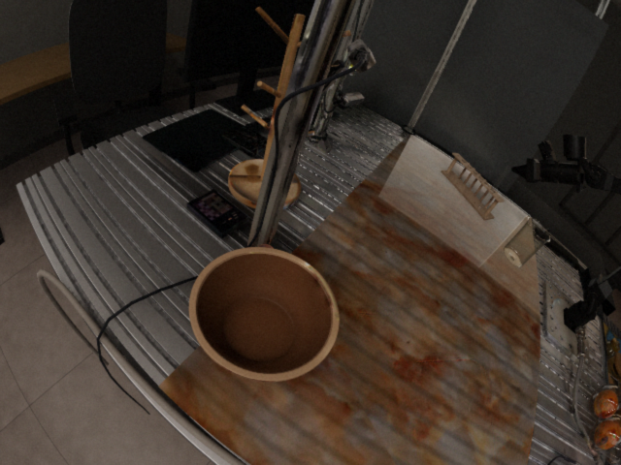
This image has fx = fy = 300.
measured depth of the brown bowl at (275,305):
452 mm
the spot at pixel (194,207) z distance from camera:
530 mm
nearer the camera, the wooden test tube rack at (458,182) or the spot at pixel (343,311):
The spot at pixel (343,311)
